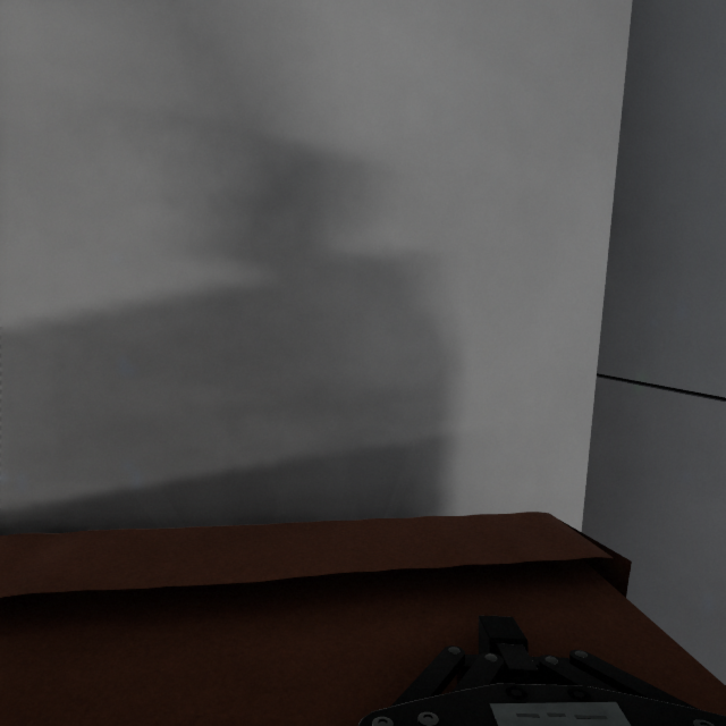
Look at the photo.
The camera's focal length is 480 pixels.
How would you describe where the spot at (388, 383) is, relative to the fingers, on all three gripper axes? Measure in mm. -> left by 31 millimeters / up by 92 millimeters / forward by 155 millimeters
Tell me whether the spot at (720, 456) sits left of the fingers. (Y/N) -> N
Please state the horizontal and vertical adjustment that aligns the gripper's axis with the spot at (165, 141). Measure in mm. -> left by 145 millimeters / up by 210 millimeters
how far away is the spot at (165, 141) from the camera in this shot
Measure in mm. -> about 241 millimeters
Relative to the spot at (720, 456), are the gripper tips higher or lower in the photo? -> lower
